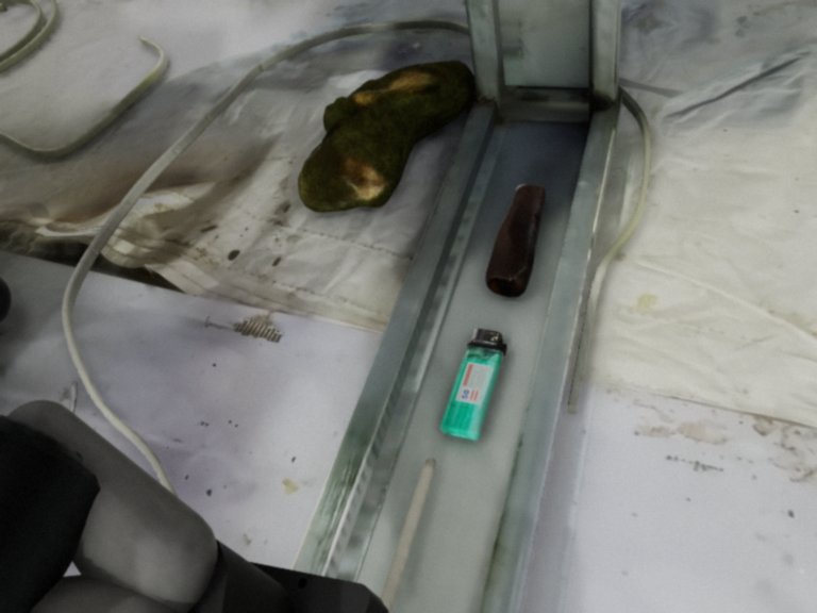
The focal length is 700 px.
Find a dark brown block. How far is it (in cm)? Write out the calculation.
Pixel: (509, 247)
Endpoints: (497, 233), (536, 244)
Size in pixels = sqrt((536 - 497)^2 + (244 - 233)^2) = 41 px
Physical size: about 3.0 cm
Depth = focal length * physical size / size in pixels = 700 * 3.0 / 41 = 51.2 cm
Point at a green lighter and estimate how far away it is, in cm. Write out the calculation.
Pixel: (474, 387)
Endpoints: (456, 377), (493, 390)
Size in pixels = sqrt((493 - 456)^2 + (390 - 377)^2) = 39 px
Physical size: about 2.6 cm
Depth = focal length * physical size / size in pixels = 700 * 2.6 / 39 = 46.7 cm
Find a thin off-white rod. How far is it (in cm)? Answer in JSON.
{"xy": [419, 493], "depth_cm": 38.7}
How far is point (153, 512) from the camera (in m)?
0.222
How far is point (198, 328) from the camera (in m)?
0.544
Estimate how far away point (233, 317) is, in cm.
54.5
